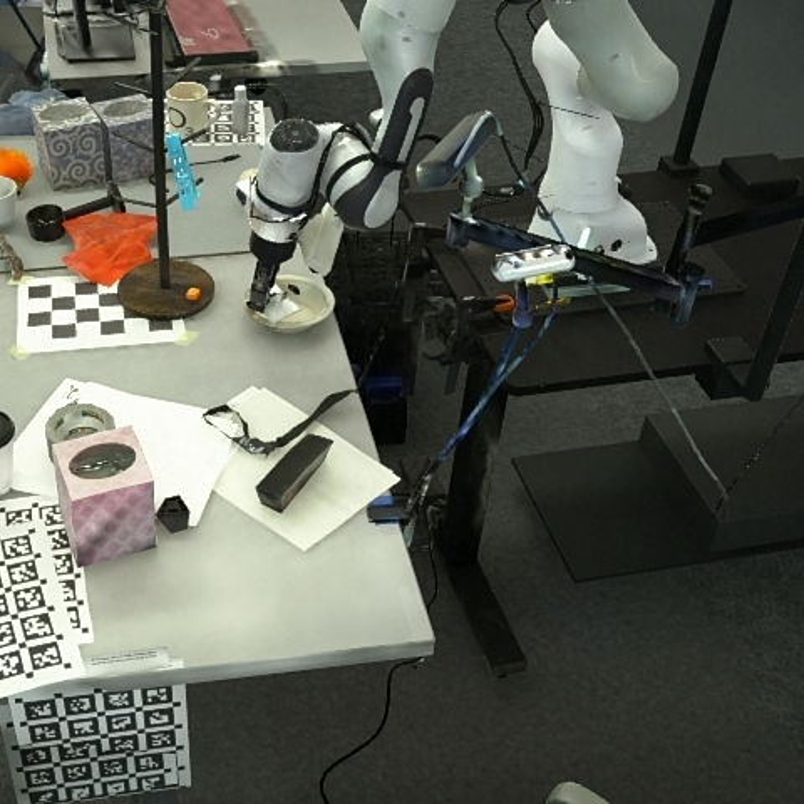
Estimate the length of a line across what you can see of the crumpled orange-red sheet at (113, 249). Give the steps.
Actual size ≈ 13.4 cm
Opposite edges: (75, 248), (150, 251)
Size in the image = sqrt((150 - 75)^2 + (251 - 248)^2) = 75 px
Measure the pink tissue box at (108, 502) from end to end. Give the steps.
Actual size ≈ 17.1 cm
Opposite edges: (90, 433), (122, 556)
Size in the image = sqrt((122 - 90)^2 + (556 - 433)^2) = 127 px
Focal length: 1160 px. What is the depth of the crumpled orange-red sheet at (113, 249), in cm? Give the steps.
Distance from the camera = focal length * actual size / size in the image = 1160 * 13.4 / 75 = 207.3 cm
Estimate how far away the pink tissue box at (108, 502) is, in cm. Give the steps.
Distance from the camera = focal length * actual size / size in the image = 1160 * 17.1 / 127 = 156.2 cm
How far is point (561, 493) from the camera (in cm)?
261.5
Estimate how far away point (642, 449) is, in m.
2.72
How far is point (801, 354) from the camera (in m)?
1.88
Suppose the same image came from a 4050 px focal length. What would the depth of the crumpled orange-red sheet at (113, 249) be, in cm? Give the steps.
Distance from the camera = focal length * actual size / size in the image = 4050 * 13.4 / 75 = 723.6 cm
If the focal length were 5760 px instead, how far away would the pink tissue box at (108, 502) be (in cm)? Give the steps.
Distance from the camera = focal length * actual size / size in the image = 5760 * 17.1 / 127 = 775.6 cm
